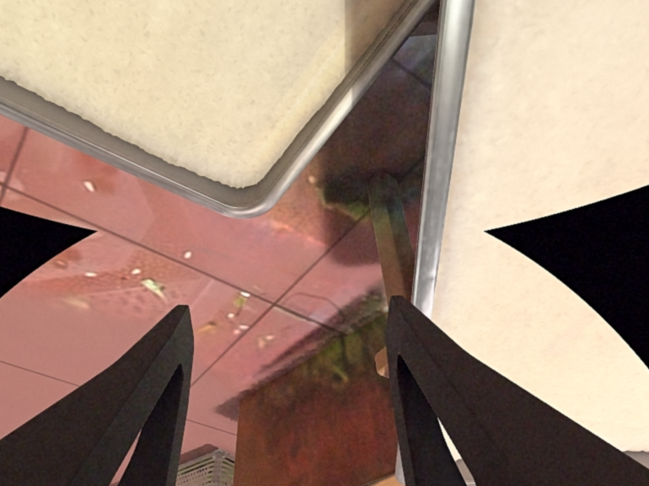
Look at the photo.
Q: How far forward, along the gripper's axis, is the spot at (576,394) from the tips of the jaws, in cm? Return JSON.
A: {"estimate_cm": 18.5}
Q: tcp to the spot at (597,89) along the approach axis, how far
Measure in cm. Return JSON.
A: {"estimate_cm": 14.8}
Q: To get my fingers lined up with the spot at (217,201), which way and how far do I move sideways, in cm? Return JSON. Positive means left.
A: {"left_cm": 6.3}
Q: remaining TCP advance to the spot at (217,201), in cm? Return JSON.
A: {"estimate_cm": 29.2}
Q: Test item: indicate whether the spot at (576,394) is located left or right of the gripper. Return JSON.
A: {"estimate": "right"}
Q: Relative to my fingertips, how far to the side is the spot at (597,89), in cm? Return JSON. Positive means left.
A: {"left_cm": -14.5}
